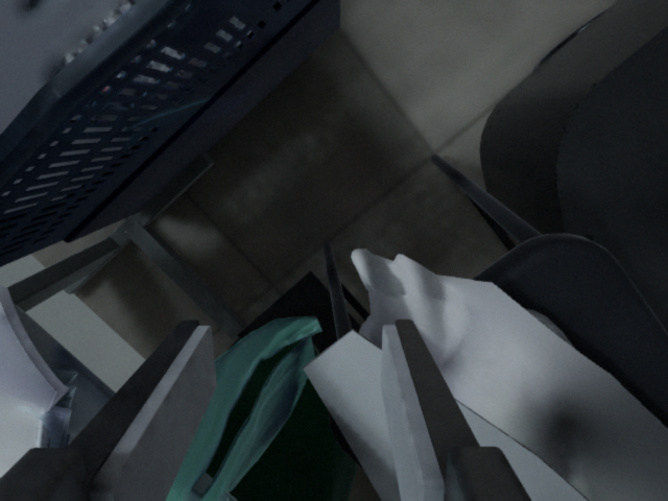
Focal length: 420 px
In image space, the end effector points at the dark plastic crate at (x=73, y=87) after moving up.
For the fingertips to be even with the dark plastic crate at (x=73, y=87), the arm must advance 22.2 centimeters.
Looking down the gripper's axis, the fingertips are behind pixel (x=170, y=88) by 37.7 centimeters.
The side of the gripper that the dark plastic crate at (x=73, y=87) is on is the left.
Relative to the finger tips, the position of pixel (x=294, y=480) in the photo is lower.
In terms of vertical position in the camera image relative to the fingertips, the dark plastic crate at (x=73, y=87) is further up.
